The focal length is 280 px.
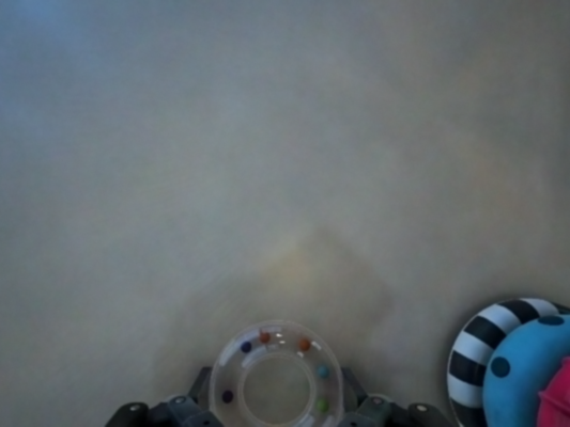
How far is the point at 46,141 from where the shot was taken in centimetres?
19.4

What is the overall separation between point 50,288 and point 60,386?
0.214 feet

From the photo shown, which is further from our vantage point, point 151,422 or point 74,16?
point 74,16

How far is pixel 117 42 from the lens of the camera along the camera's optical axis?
0.671 feet

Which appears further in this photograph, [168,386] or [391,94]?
[391,94]

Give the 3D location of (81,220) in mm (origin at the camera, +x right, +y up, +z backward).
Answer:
(-145, -5, -189)

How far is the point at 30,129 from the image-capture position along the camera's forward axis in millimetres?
195

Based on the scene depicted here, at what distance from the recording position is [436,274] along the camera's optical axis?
194 millimetres

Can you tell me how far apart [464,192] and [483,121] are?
0.183ft

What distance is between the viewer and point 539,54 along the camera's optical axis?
215 mm

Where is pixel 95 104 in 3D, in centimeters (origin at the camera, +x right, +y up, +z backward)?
(-14.1, 8.2, -19.9)

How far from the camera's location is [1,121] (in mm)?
194

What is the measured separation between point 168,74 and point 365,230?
7.30 inches

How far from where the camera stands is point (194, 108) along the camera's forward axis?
20.1 centimetres

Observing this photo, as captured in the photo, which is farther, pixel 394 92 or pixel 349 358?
pixel 394 92

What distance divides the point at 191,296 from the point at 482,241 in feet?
0.672

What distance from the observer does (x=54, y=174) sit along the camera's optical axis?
19.2cm
